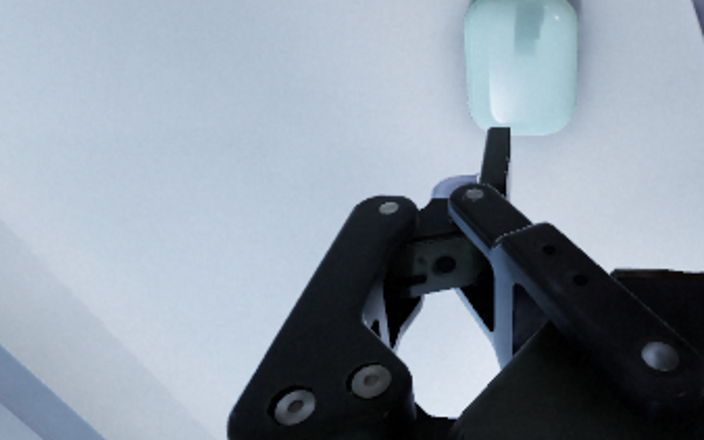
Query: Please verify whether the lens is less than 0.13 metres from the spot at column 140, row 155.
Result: Nope.
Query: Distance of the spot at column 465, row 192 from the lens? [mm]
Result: Roughly 116 millimetres from the viewpoint.
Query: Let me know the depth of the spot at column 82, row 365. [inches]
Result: Its depth is about 15.5 inches.
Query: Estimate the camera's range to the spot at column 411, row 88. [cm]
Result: Estimated at 22.6 centimetres.
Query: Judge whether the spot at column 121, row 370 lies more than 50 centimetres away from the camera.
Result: Nope.
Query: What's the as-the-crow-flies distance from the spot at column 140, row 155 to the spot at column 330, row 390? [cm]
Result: 23.5 centimetres
